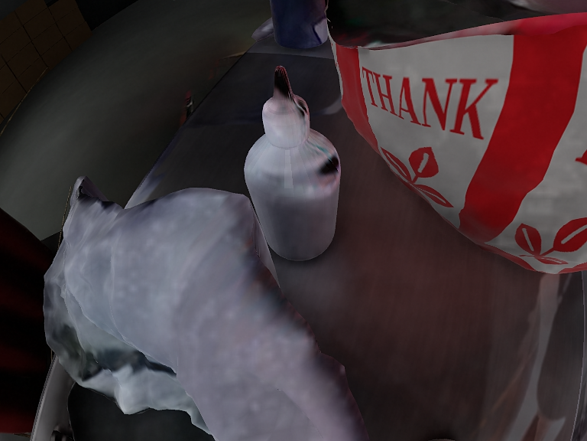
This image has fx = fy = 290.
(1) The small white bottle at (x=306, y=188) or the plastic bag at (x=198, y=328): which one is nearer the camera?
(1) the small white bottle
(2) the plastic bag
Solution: 2
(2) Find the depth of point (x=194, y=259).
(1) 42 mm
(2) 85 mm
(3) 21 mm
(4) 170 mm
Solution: 2
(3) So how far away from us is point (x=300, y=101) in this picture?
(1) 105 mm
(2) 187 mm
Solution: 1
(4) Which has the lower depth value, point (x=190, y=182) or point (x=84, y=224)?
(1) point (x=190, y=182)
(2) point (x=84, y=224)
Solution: 2
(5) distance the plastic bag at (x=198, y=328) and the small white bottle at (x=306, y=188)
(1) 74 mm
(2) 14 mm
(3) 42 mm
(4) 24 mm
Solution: 1
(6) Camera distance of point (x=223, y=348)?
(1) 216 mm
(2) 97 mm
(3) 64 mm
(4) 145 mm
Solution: 3
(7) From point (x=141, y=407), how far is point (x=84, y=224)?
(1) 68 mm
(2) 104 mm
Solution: 2
